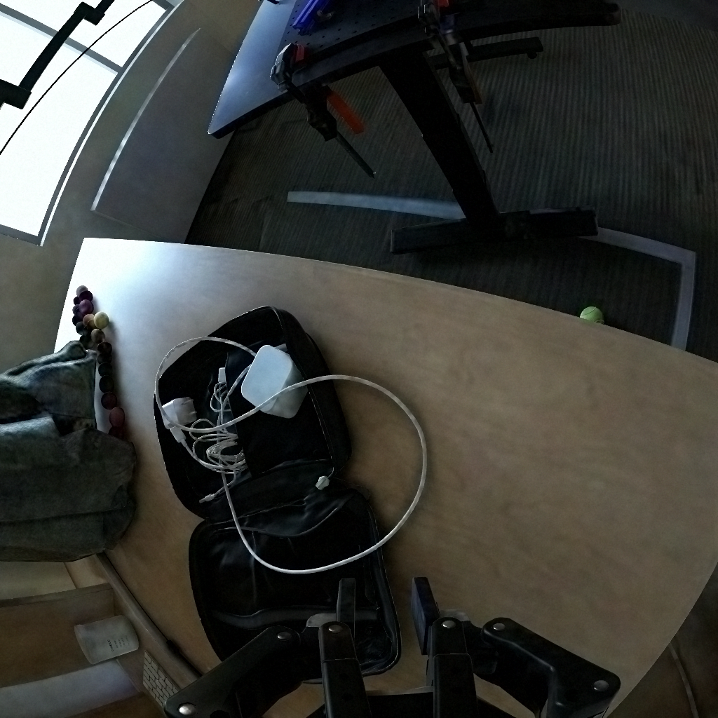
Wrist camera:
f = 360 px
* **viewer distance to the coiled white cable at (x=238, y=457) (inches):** 11.8
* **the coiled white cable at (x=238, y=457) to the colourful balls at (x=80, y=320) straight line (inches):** 21.9
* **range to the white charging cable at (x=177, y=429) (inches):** 13.0
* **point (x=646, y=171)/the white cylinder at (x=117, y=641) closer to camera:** white cylinder at (x=117, y=641)
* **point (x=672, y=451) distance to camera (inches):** 6.2
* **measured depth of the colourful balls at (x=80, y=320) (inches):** 22.6
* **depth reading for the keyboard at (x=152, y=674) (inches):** 13.6
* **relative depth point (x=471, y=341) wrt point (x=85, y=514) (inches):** -6.5
